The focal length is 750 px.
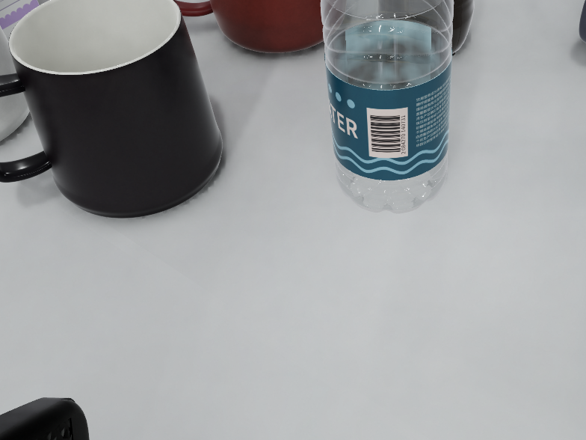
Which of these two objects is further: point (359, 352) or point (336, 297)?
point (336, 297)

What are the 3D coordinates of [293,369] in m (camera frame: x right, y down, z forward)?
(0.000, 0.066, 0.331)

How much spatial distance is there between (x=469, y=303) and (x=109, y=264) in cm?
18.0

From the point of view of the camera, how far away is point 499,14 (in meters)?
0.525

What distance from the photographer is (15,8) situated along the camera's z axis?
551mm

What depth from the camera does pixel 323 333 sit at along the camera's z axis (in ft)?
1.125

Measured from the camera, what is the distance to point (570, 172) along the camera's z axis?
40.3 centimetres

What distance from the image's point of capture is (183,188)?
0.407 m

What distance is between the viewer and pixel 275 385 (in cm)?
32.5

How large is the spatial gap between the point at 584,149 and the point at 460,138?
0.070m

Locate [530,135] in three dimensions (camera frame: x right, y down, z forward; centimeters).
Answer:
(13.7, -4.9, 42.8)

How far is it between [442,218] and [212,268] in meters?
0.120

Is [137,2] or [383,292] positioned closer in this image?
[383,292]

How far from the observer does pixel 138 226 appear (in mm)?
407

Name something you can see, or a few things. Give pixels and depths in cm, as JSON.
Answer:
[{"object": "black cup", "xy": [120, 93], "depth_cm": 36.2}, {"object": "clear water bottle", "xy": [409, 15], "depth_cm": 31.2}]

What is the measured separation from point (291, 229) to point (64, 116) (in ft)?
0.398

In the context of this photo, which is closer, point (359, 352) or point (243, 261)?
point (359, 352)

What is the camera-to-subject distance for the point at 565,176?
401mm
